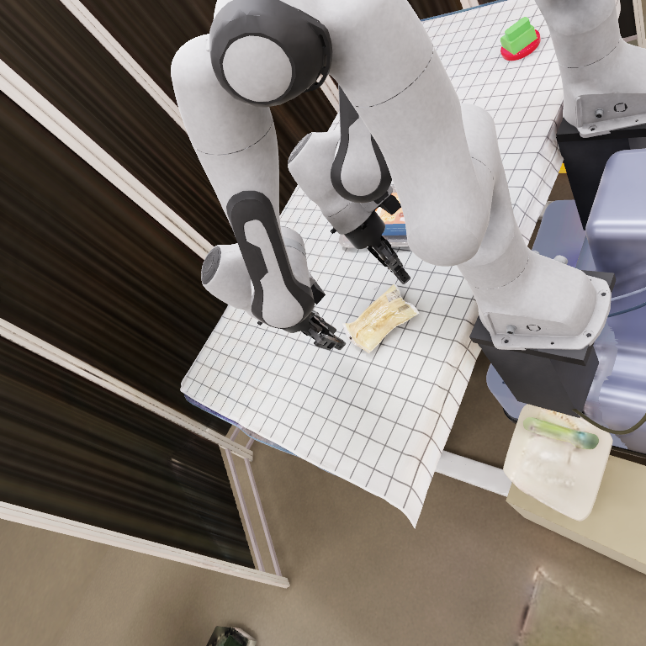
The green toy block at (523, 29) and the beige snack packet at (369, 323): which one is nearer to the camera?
Going with the beige snack packet.
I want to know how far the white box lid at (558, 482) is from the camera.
The depth is 1169mm.
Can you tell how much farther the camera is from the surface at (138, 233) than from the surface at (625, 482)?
390mm farther.
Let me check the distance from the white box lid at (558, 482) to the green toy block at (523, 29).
That's roughly 1083mm.
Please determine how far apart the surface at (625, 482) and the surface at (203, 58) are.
Approximately 1245mm.
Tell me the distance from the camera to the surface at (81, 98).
About 1507mm from the camera.
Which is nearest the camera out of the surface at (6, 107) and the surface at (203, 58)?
The surface at (203, 58) is closer to the camera.
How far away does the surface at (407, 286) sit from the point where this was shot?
1157mm from the camera.
